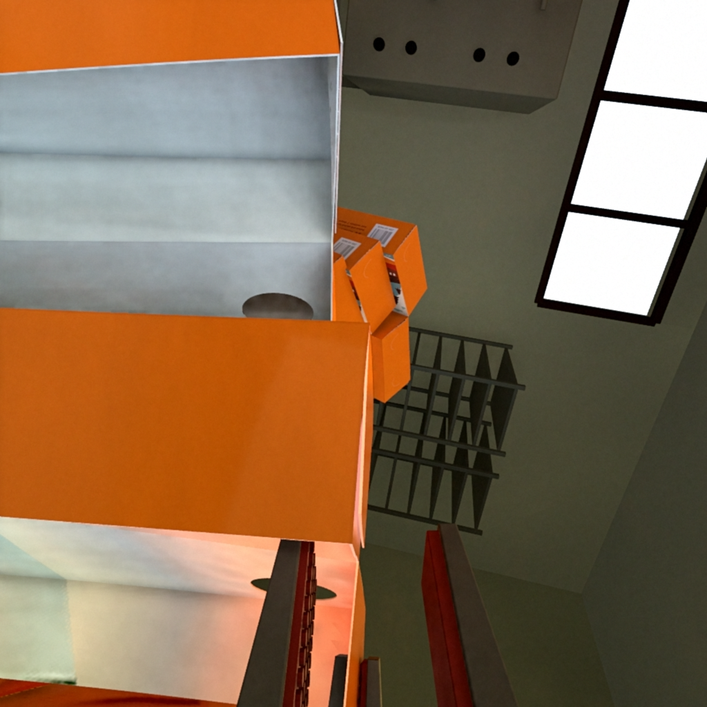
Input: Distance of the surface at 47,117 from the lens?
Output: 0.215 metres
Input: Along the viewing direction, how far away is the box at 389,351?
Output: 0.519 metres
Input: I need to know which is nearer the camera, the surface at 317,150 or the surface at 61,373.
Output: the surface at 61,373
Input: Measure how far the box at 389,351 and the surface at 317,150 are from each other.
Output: 0.304 metres
